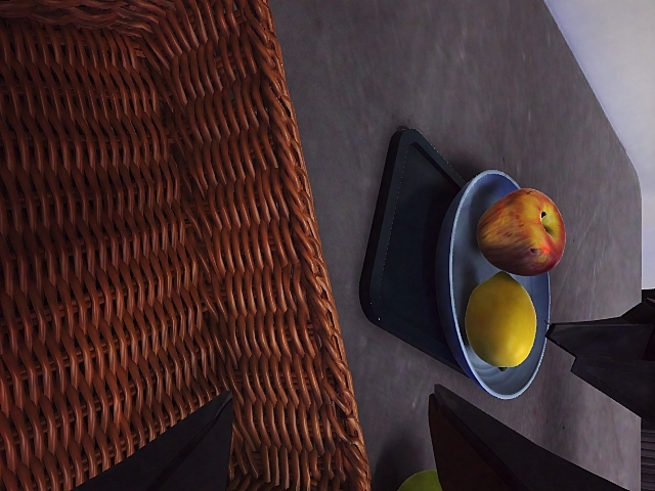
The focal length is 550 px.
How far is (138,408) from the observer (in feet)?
0.78

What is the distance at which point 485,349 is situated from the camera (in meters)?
0.43

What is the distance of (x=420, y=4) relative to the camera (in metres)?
0.48

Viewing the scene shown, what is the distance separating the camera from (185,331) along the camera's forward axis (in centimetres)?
26.0

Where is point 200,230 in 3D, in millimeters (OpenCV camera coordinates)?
(-63, -7, 268)

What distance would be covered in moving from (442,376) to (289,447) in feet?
0.71

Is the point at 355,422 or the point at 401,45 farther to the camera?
the point at 401,45

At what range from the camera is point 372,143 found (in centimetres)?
40.9

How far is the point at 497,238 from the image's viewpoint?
0.45m

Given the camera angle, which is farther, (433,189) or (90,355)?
(433,189)

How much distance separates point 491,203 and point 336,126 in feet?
0.69

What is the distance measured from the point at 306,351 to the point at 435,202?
0.24 meters

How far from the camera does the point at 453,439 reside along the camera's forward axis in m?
0.11

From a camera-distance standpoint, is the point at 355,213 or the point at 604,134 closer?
the point at 355,213

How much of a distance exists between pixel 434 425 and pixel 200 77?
0.650 feet

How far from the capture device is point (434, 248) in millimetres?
452

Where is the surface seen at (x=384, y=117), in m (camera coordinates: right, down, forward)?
(0.044, -0.100, 0.424)
